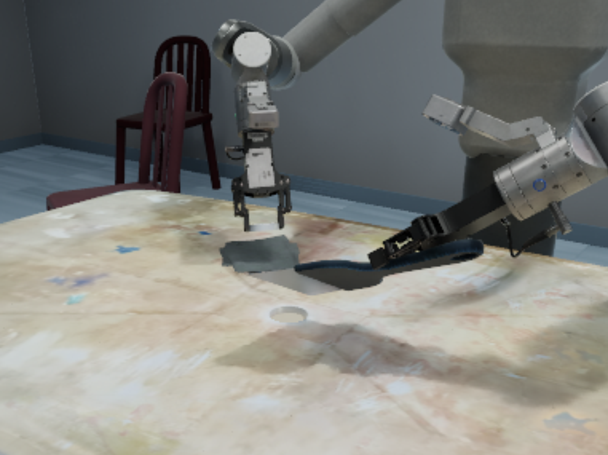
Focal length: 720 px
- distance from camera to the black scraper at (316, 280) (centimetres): 83.0
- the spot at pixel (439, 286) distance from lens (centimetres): 103.5
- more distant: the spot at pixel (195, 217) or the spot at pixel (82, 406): spot at pixel (195, 217)
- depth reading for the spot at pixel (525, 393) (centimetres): 76.3
